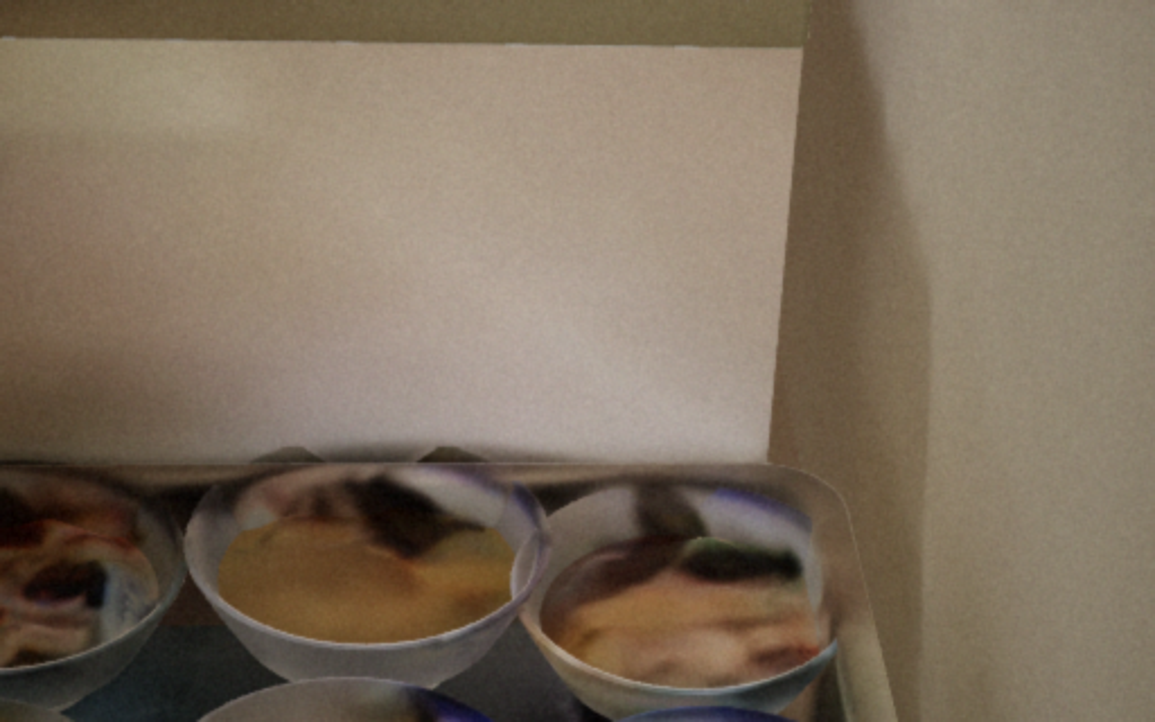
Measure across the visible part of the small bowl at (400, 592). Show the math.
Real size ~ 11.9 cm
Opposite edges: (201, 589), (539, 584)
Size in pixels = sqrt((539 - 201)**2 + (589 - 584)**2) = 338 px
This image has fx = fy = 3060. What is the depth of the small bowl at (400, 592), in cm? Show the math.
Depth = focal length * real size / size in pixels = 3060 * 11.9 / 338 = 107.7 cm
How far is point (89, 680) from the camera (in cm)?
106.6
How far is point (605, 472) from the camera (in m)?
1.143
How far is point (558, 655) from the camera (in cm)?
105.7
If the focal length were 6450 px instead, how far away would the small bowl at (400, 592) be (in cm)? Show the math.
Depth = focal length * real size / size in pixels = 6450 * 11.9 / 338 = 227.1 cm
